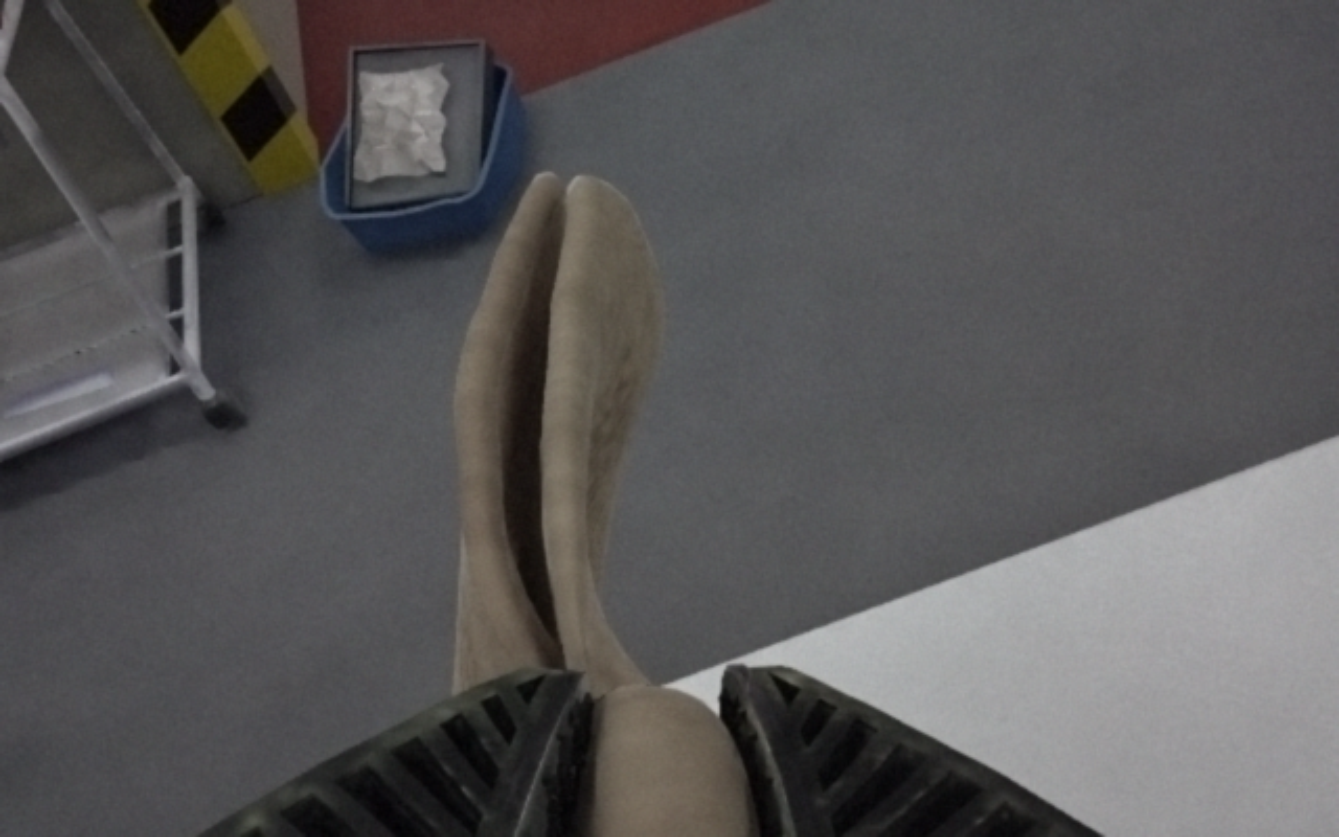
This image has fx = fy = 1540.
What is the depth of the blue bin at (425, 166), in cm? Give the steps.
Real size: about 27.7 cm
Edge pixels: (423, 41), (423, 244)
Apparent size = 244 - 41 = 203 px
Distance from the camera = focal length * real size / apparent size = 1540 * 27.7 / 203 = 210.1 cm
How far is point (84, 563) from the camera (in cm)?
181.8
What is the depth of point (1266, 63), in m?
1.793
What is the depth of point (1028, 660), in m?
0.526
